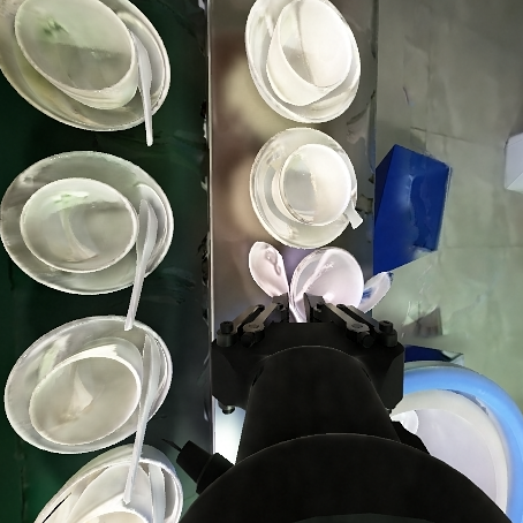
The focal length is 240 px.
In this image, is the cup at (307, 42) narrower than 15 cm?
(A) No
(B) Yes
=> B
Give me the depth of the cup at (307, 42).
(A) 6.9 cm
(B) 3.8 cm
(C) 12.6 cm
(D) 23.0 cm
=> D
